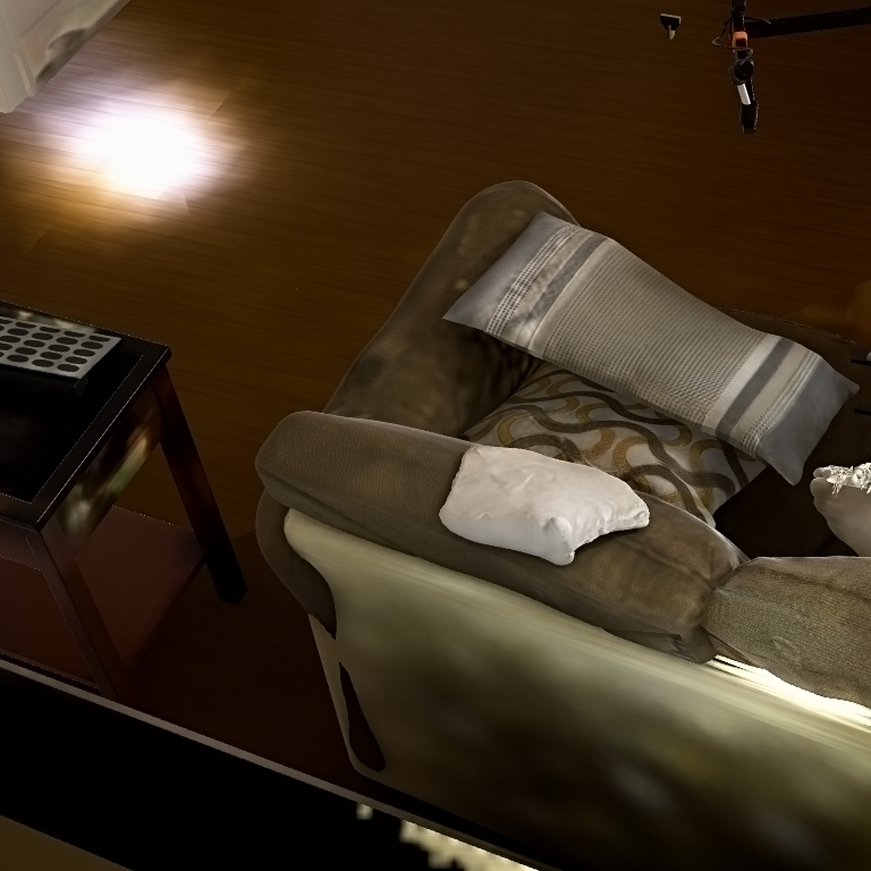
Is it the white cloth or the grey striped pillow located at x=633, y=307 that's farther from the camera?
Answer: the grey striped pillow
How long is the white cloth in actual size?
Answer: 0.25 m
